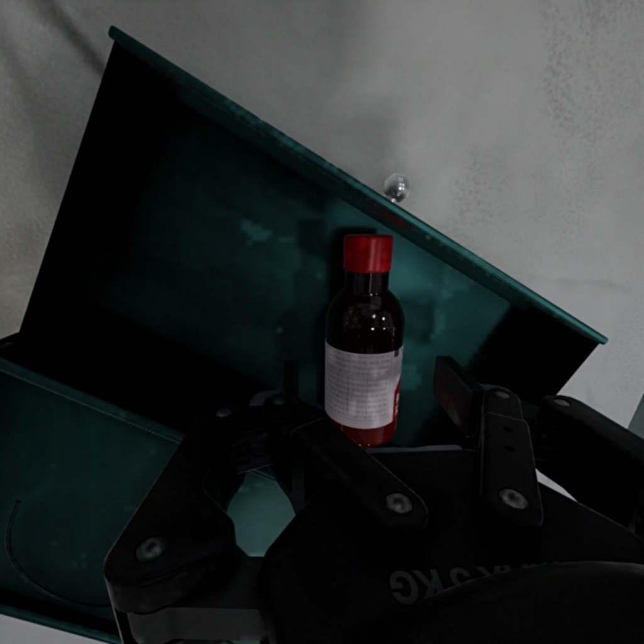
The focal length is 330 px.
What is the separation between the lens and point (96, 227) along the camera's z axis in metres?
0.15

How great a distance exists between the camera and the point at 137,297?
195 millimetres

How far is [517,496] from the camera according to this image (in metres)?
0.07

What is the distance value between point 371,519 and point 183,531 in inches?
1.52

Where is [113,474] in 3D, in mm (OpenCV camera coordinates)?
(-98, 71, 154)

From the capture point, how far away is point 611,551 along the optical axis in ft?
0.22

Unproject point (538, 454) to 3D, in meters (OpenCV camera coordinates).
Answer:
(0.077, 0.047, 0.117)

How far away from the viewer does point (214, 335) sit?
0.671ft

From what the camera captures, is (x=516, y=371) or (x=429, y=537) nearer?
(x=429, y=537)

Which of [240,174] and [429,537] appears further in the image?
[240,174]

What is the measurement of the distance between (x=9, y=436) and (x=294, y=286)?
15.1 centimetres

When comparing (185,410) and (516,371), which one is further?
(516,371)

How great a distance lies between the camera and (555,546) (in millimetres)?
68

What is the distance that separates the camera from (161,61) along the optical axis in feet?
0.38

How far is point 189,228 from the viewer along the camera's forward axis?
185 mm

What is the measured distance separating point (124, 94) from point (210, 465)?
14.1cm

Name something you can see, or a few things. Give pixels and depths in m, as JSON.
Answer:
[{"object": "small bottle", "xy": [367, 369], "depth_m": 0.169}]

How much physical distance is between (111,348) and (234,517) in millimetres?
106
